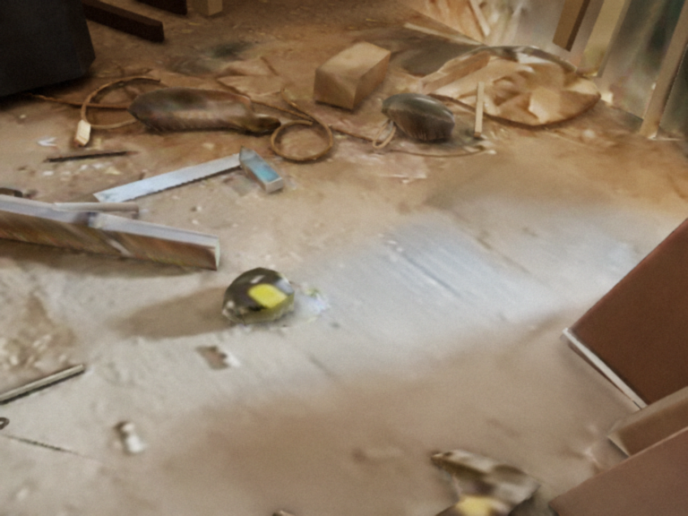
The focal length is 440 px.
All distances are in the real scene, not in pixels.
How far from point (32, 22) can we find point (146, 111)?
9.45 inches

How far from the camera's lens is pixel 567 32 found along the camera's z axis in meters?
1.285

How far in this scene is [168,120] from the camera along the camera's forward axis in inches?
34.43

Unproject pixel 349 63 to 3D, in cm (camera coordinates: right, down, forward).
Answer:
(1.4, -46.5, 105.7)

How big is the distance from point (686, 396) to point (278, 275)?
0.483 metres

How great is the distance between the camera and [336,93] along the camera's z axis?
3.418ft

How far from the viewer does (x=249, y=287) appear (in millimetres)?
600

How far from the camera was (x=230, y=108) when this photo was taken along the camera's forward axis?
3.018 feet

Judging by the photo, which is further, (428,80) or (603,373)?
(428,80)

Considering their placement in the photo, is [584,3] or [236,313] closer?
[236,313]

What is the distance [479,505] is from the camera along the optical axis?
0.467 metres

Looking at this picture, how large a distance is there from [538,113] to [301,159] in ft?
2.183

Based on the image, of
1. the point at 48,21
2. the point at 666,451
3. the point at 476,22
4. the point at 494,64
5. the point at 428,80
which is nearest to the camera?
the point at 666,451

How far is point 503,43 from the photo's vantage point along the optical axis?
1.467 metres

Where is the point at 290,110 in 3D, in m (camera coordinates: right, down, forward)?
(-0.121, -0.333, 1.003)

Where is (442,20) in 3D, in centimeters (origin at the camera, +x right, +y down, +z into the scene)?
(34.9, -83.8, 156.1)

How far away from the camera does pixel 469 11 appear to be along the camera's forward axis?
4.929ft

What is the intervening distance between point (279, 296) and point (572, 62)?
1280 mm

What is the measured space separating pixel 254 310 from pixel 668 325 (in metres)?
0.489

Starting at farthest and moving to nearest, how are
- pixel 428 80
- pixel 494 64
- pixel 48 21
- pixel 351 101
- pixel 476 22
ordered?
1. pixel 476 22
2. pixel 494 64
3. pixel 428 80
4. pixel 351 101
5. pixel 48 21

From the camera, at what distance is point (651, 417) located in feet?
1.605

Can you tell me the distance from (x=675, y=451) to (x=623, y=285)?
283 millimetres

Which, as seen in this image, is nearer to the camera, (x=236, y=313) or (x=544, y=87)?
(x=236, y=313)
